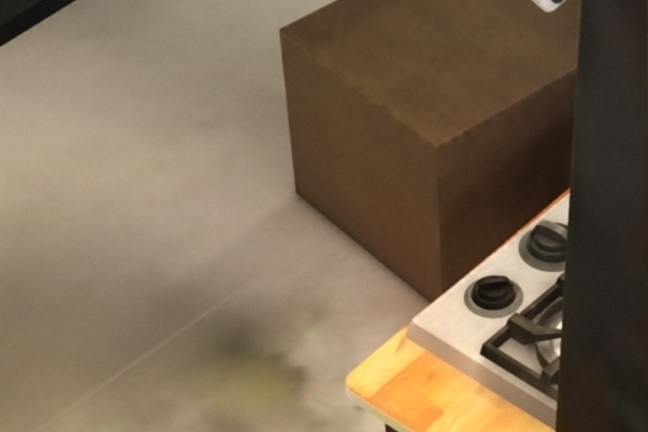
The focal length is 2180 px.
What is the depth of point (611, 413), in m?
1.637
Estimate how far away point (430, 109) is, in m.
2.533
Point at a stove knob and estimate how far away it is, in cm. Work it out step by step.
Location: (497, 297)
Edges: (471, 292), (515, 292)
Size in the image = 515 - 471 = 44 px
Real size ≈ 3.8 cm
Depth = focal length * real size / size in the image = 2180 * 3.8 / 44 = 188.3 cm
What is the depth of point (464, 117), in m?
2.522
